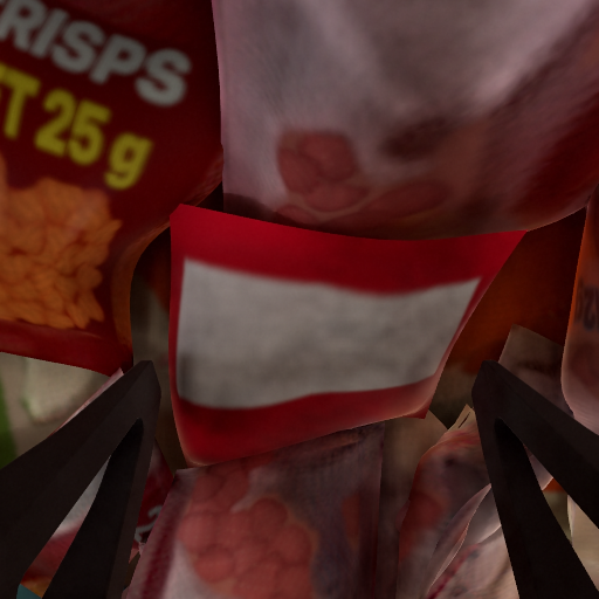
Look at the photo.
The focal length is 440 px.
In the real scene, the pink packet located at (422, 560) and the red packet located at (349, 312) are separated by 0.099 m, point to point.
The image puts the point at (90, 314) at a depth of 0.119 m.
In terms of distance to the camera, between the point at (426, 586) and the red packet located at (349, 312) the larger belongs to the point at (426, 586).
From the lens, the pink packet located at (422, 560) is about 0.147 m away.
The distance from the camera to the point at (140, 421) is 0.111 m.
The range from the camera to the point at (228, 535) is 0.126 m.
